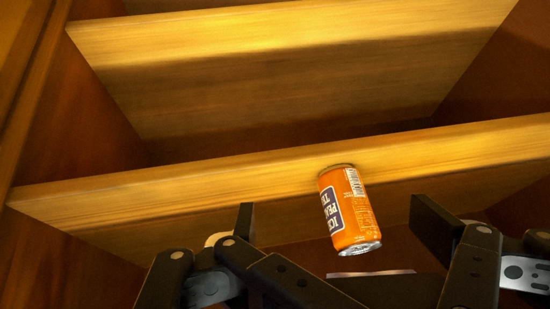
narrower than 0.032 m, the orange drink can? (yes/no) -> No.
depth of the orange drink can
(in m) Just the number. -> 0.346
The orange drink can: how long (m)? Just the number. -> 0.116
